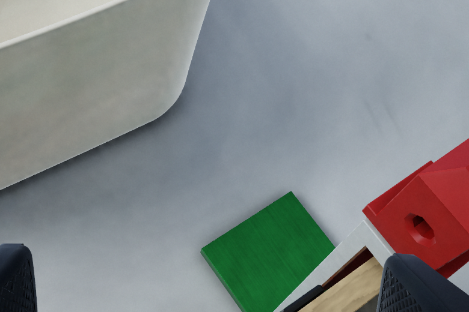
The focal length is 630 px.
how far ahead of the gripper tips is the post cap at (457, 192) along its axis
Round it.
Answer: 3 cm.
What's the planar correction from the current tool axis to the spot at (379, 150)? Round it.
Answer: Right: 11 cm, then down: 8 cm.
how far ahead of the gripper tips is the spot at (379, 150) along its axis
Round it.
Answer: 27 cm.
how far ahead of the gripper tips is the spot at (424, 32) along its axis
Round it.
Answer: 34 cm.
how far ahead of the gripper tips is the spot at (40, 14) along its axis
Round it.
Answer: 31 cm.
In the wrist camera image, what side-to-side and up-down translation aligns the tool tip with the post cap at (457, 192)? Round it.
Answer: Right: 6 cm, then up: 1 cm.
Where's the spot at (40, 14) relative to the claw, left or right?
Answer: Left.
